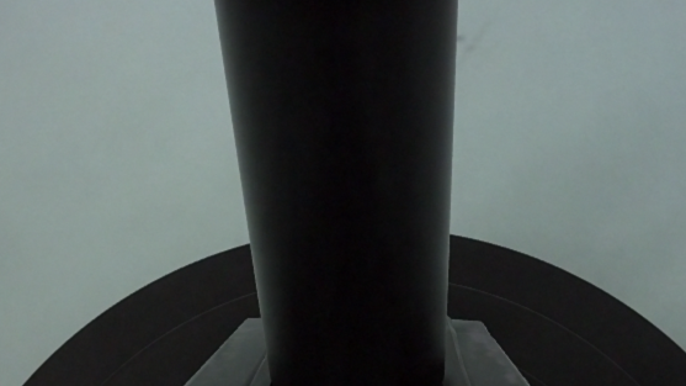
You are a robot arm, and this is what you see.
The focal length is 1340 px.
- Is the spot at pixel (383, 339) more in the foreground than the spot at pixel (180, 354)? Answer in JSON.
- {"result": true}
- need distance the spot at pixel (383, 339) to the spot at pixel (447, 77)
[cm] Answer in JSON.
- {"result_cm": 2.6}
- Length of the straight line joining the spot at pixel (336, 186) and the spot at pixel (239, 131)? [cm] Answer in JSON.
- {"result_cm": 0.8}
